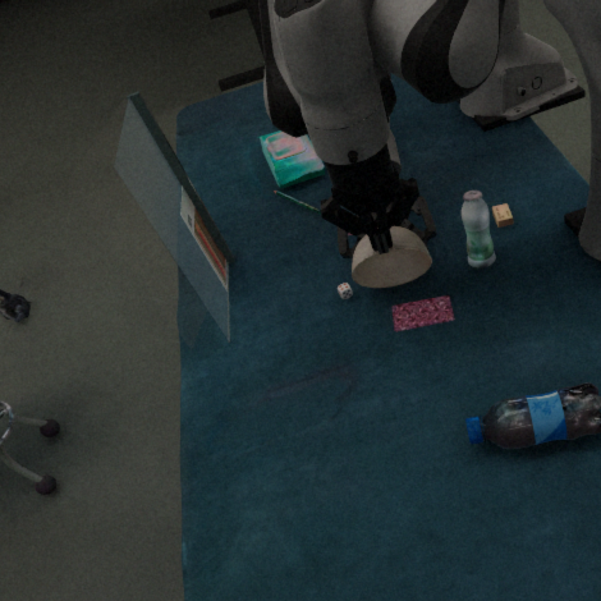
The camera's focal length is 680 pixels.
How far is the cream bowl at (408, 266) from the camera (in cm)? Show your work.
Physical size ≈ 10.7 cm
Edge pixels: (351, 270), (425, 246)
Size in the image = √((425 − 351)² + (270 − 246)²) = 78 px
Depth = focal length × physical size / size in the image = 680 × 10.7 / 78 = 93.3 cm
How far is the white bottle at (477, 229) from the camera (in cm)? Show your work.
Physical size ≈ 11.5 cm
Edge pixels: (471, 190), (483, 267)
Size in the image = √((483 − 471)² + (267 − 190)²) = 78 px
Depth = focal length × physical size / size in the image = 680 × 11.5 / 78 = 100.3 cm
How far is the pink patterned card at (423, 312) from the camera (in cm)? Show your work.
Physical size ≈ 8.6 cm
Edge pixels: (392, 319), (452, 307)
Size in the image = √((452 − 392)² + (319 − 307)²) = 61 px
Depth = focal length × physical size / size in the image = 680 × 8.6 / 61 = 95.9 cm
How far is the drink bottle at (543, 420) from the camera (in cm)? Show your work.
Physical size ≈ 5.1 cm
Edge pixels: (538, 395), (547, 440)
Size in the image = √((547 − 538)² + (440 − 395)²) = 46 px
Depth = focal length × physical size / size in the image = 680 × 5.1 / 46 = 75.4 cm
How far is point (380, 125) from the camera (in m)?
0.726
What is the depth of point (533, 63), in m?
1.223
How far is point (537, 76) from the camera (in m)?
1.241
